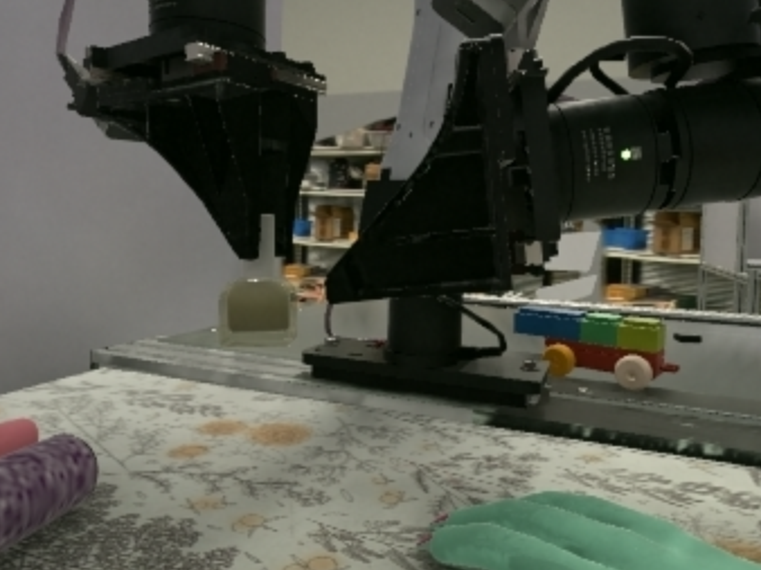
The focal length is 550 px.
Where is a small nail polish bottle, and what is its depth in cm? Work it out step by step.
Position in the image: (269, 305)
Endpoints: (218, 312), (296, 312)
Size in pixels = 296 − 218 = 78 px
Physical size ≈ 3.6 cm
Distance from the camera = focal length × physical size / size in pixels = 550 × 3.6 / 78 = 25.4 cm
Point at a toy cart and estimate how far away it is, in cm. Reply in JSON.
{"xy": [575, 332], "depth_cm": 49.4}
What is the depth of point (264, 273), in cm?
26.6
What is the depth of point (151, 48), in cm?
25.4
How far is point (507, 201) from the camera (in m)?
0.253
